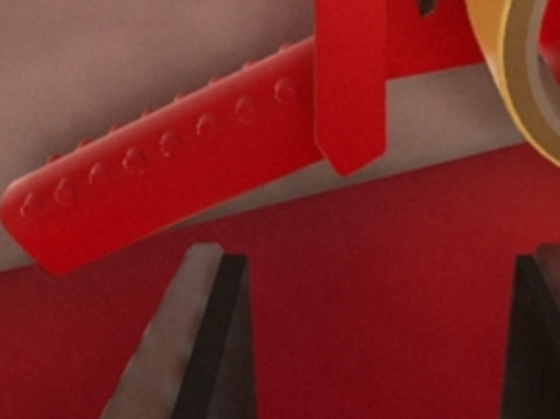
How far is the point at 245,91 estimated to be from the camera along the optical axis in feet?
0.601

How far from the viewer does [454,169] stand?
0.229 meters

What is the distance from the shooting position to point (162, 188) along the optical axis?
0.650 feet

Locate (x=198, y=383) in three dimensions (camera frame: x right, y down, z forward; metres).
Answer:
(-0.007, 0.016, 0.067)

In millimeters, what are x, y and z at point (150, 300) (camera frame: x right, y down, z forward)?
(-39, 28, 227)

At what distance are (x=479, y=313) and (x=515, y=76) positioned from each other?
59mm

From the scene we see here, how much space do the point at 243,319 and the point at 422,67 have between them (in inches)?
5.74

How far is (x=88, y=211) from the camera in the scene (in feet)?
0.669

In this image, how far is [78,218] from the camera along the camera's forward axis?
20.6 cm

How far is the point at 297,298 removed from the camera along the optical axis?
0.673 ft

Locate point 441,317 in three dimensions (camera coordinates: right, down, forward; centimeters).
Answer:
(4.1, 2.7, 18.1)

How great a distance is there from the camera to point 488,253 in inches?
7.62

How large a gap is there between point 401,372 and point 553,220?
0.206 feet

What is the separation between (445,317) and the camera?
18.1 cm

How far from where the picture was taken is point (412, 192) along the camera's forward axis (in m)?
0.226

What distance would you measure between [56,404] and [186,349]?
5.82 inches
